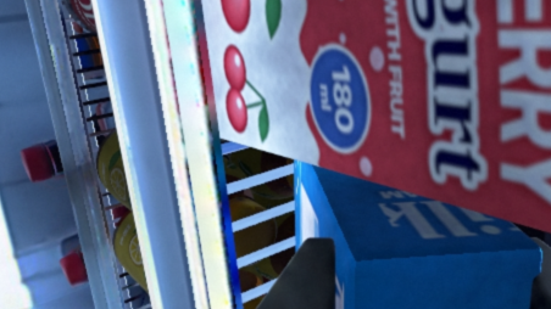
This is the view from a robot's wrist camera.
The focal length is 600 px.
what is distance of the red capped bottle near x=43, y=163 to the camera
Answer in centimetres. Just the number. 52.3
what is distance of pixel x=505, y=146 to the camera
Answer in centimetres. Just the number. 6.8
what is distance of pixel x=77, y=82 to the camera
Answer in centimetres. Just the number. 35.8
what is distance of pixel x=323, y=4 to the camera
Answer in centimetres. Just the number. 9.0
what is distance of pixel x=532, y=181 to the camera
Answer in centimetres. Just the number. 6.6
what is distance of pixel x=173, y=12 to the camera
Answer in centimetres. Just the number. 11.6
